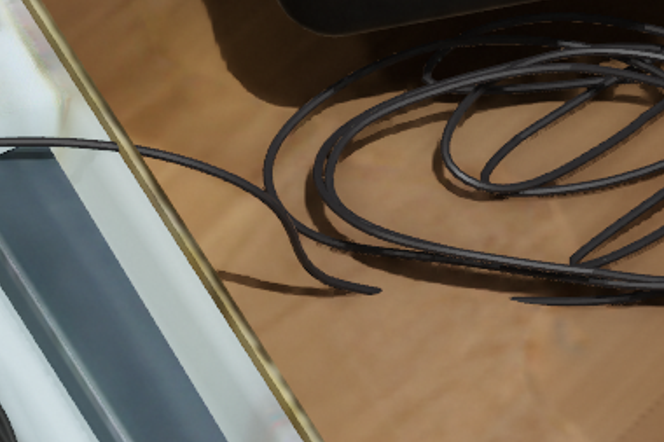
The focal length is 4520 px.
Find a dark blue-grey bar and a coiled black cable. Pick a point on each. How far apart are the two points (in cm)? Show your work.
Dark blue-grey bar: pixel (89, 318), depth ≈ 162.5 cm
Coiled black cable: pixel (341, 138), depth ≈ 175.6 cm
Offset across the image ≈ 11.6 cm
Depth offset = 175.6 − 162.5 = 13.1 cm
Distance = √(offset across the image² + depth offset²) = √(11.6² + 13.1²) = 17.5 cm
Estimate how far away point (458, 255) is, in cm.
171.9
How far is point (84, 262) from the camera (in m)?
1.64
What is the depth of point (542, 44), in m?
1.79
